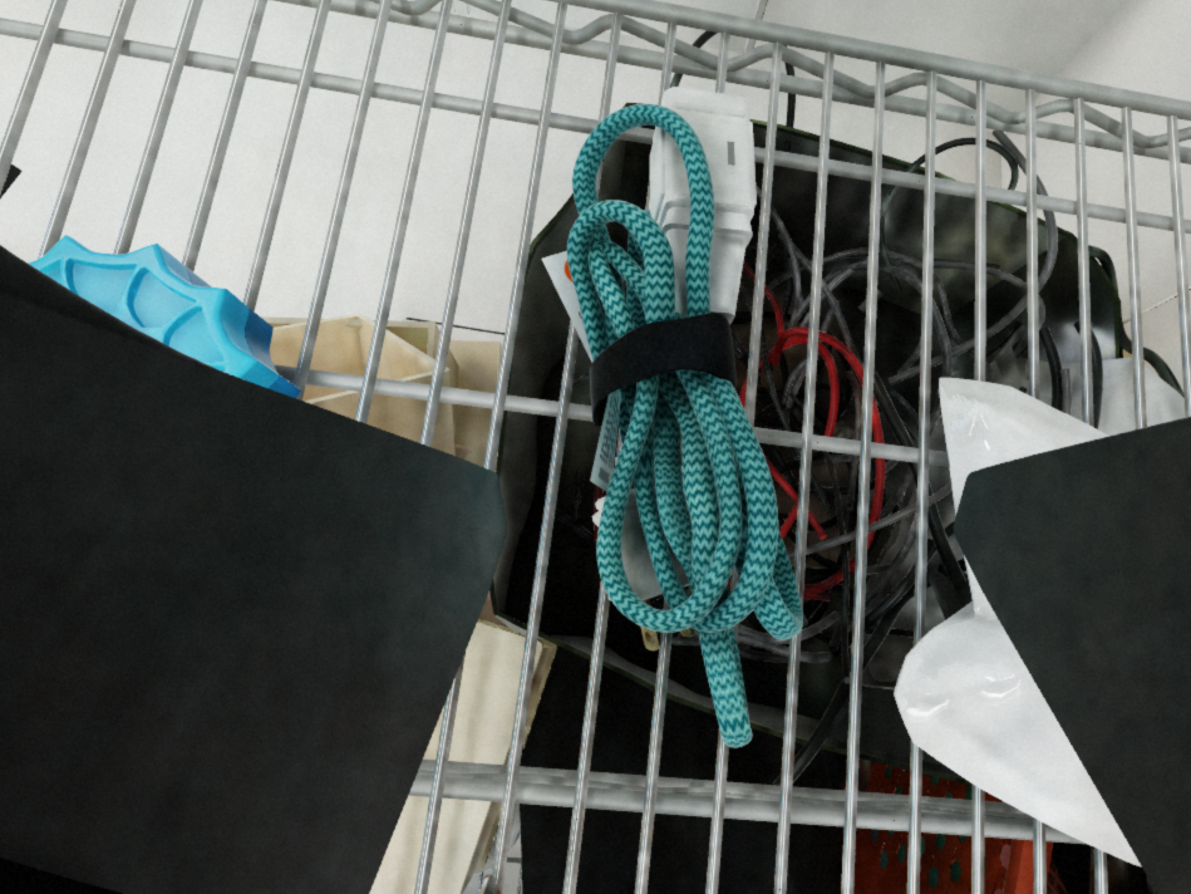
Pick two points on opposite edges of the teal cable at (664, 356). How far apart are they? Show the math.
Real span ≈ 14.2 cm
Edge pixels: (638, 104), (693, 635)
Span in pixels = sqrt((693 - 638)^2 + (635 - 104)^2) = 534 px
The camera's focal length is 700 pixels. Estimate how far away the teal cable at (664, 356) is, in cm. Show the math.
Distance from the camera = focal length * real span / span in pixels = 700 * 14.2 / 534 = 18.6 cm
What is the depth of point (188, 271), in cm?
19.5
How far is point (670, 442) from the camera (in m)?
0.19
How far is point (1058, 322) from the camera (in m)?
0.38
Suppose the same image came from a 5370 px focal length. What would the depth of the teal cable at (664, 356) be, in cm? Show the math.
Distance from the camera = focal length * real span / span in pixels = 5370 * 14.2 / 534 = 142.8 cm
